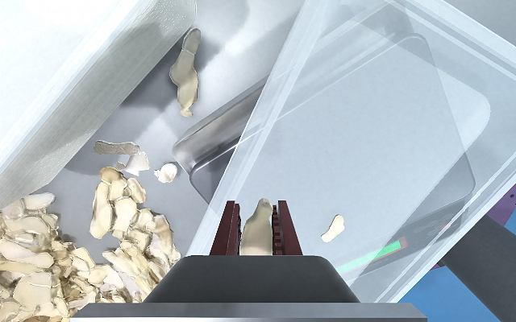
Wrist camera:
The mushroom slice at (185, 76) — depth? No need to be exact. 9 inches
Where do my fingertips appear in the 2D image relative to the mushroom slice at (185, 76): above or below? below
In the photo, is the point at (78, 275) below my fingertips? yes
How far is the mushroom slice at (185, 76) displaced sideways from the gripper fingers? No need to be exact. left by 3 inches
